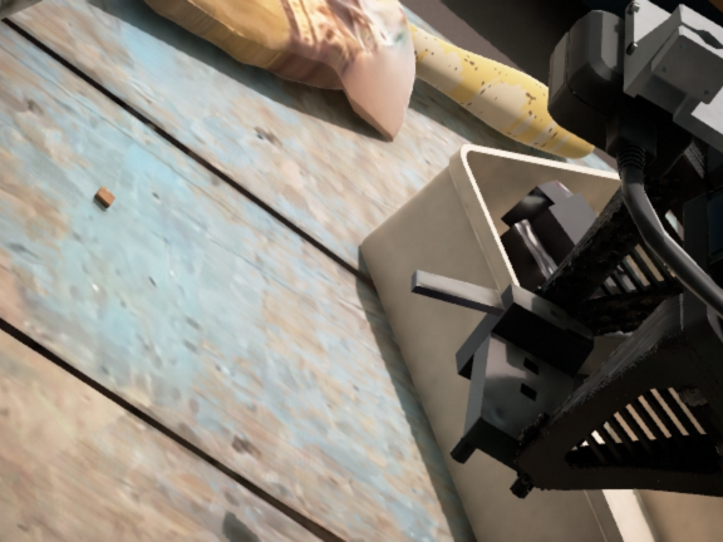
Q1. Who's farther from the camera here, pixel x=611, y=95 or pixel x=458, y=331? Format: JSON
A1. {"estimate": "pixel x=458, y=331"}

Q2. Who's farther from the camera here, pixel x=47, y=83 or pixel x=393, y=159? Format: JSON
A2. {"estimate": "pixel x=393, y=159"}

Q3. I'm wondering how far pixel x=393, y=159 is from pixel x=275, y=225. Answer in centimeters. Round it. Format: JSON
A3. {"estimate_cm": 11}

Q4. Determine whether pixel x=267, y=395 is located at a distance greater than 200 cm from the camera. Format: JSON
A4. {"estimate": false}

